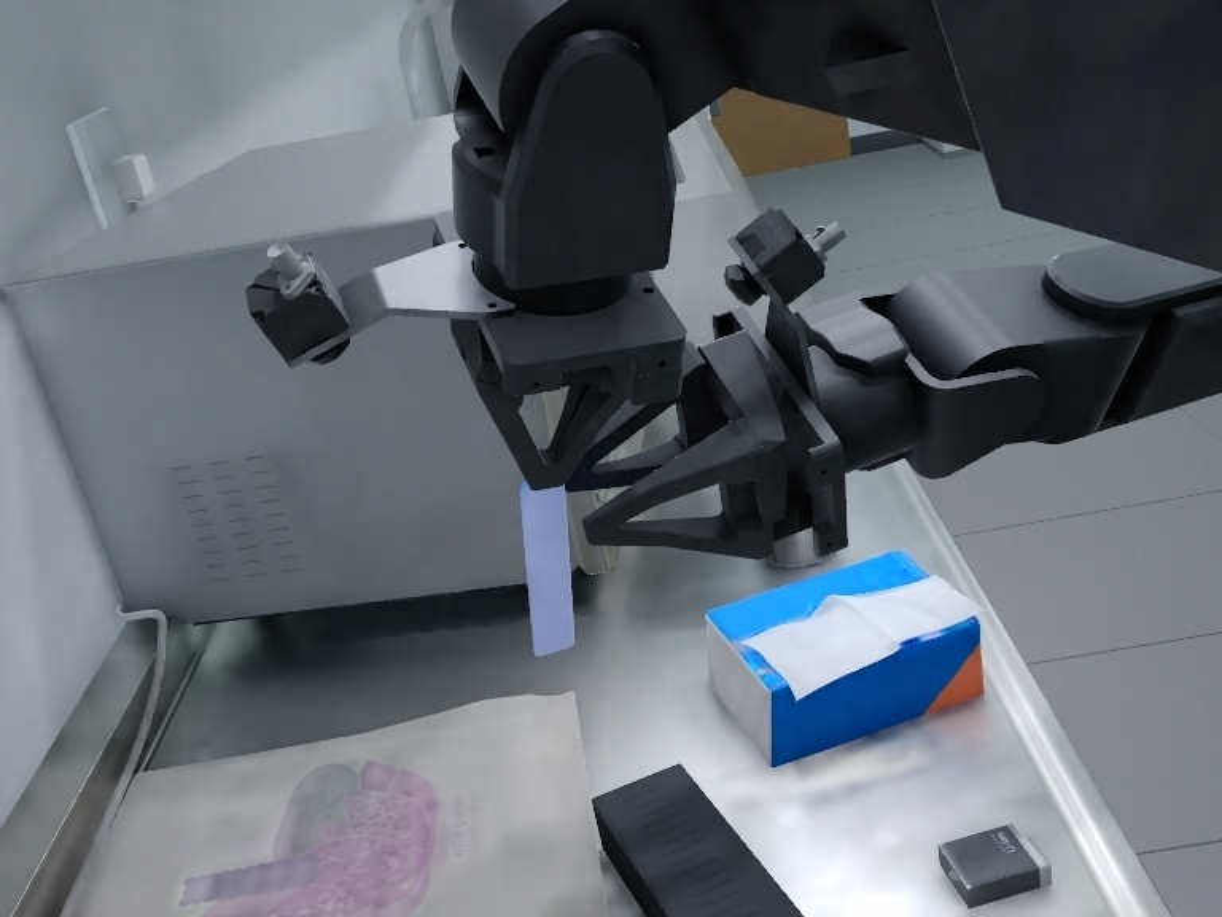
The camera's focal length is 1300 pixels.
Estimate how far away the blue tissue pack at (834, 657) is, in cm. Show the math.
Physical size ≈ 16.1 cm
Opposite edges: (719, 696), (981, 609)
Size in the image = sqrt((981 - 719)^2 + (696 - 609)^2) = 276 px
Depth = focal length * physical size / size in the image = 1300 * 16.1 / 276 = 75.8 cm
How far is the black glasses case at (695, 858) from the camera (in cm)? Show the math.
Physical size ≈ 6.0 cm
Opposite edges: (638, 905), (733, 828)
Size in the image = sqrt((733 - 638)^2 + (905 - 828)^2) = 122 px
Depth = focal length * physical size / size in the image = 1300 * 6.0 / 122 = 63.9 cm
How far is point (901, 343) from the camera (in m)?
0.536
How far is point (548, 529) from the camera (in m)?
0.545
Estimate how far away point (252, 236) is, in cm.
85.3
